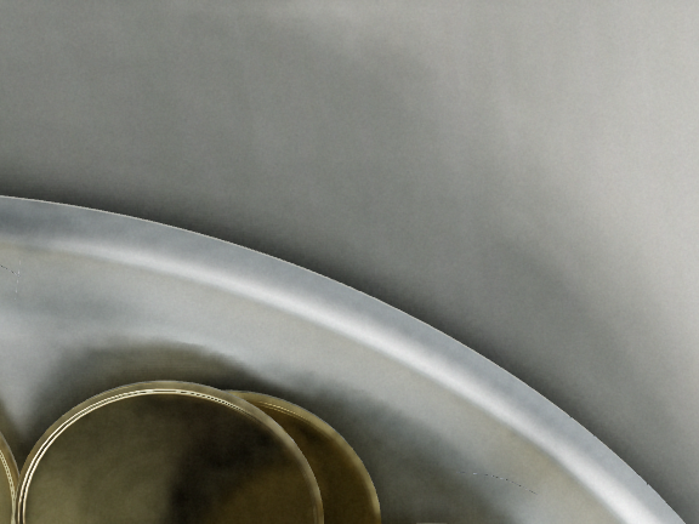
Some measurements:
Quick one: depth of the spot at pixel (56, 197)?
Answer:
116 millimetres.
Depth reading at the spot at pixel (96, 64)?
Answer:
The spot at pixel (96, 64) sits about 112 millimetres away.
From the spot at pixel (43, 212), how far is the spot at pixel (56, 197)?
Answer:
That's roughly 19 millimetres.
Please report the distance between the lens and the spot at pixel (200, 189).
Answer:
It's roughly 116 millimetres from the lens.
